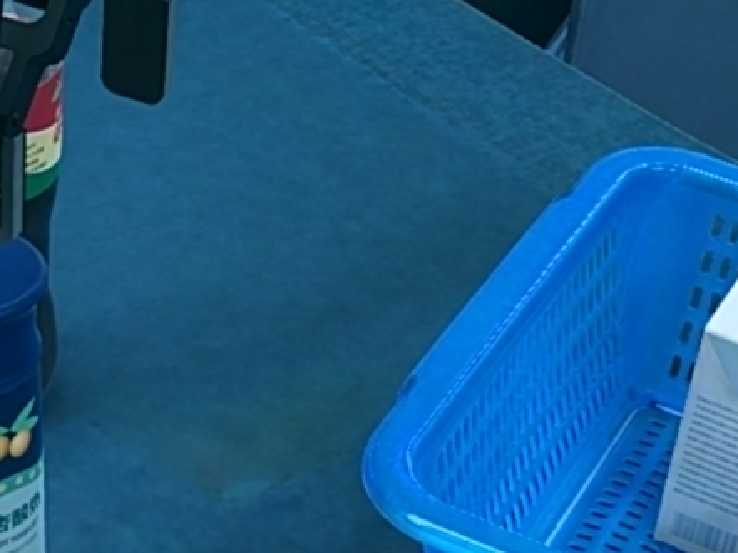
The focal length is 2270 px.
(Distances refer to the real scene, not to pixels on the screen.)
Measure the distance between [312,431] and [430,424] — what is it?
6.30 inches

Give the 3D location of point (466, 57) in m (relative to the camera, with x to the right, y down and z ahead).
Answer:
(0.050, -0.112, 1.181)

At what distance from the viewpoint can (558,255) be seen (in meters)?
0.867

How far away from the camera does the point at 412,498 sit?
74.5cm

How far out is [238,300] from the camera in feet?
3.273

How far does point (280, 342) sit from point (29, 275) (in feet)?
0.904

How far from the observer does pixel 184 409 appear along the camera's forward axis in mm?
935

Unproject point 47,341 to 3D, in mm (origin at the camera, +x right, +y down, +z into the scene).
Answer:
(-129, 26, 906)

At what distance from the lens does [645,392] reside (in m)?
0.962

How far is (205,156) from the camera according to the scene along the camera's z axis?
1085 millimetres

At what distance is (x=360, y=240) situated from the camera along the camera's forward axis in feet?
3.422

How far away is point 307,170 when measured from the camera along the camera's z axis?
1.085 m

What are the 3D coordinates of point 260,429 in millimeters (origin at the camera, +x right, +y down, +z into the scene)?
(-45, 63, 930)

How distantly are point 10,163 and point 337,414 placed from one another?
33.2 cm

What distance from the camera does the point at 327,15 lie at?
1.202 metres
